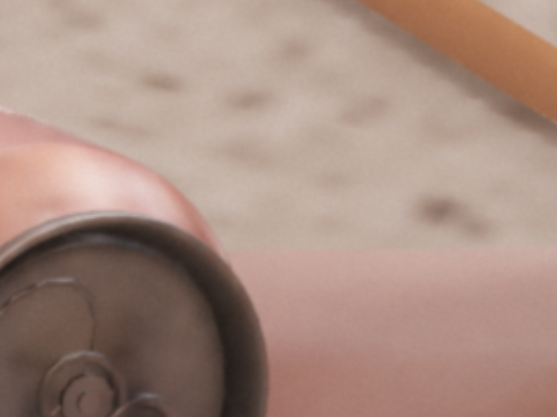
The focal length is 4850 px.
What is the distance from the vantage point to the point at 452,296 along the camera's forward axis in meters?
0.719

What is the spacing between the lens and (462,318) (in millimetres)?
709

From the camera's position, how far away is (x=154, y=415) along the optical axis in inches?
26.38

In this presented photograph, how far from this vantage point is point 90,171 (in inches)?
26.25

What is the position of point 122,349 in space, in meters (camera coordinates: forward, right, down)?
(0.665, -0.021, 0.019)

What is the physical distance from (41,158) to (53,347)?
0.026 metres

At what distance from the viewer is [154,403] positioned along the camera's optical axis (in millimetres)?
667

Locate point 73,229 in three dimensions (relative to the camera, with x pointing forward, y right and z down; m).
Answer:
(0.661, -0.028, 0.003)

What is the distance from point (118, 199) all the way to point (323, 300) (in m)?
0.079

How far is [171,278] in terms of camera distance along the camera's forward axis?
2.188ft

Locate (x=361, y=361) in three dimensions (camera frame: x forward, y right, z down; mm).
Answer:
(706, 12, 22)

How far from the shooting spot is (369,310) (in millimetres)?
723

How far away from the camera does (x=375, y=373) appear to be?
698mm

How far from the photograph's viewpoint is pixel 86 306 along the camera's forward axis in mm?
661
